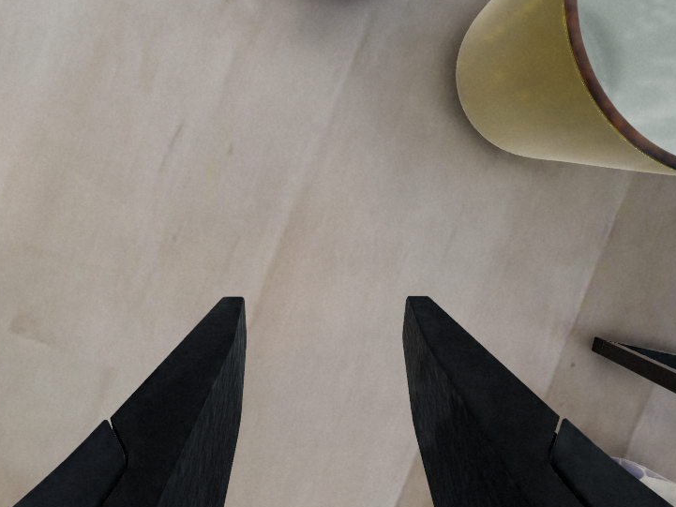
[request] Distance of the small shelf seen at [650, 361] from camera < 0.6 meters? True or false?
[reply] true
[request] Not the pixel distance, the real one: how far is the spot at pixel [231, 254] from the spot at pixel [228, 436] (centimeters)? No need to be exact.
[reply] 17 centimeters
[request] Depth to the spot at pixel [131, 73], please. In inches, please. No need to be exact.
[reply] 9 inches
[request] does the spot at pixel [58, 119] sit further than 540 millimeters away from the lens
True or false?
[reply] false
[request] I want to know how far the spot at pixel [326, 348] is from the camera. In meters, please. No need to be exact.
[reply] 0.27 meters
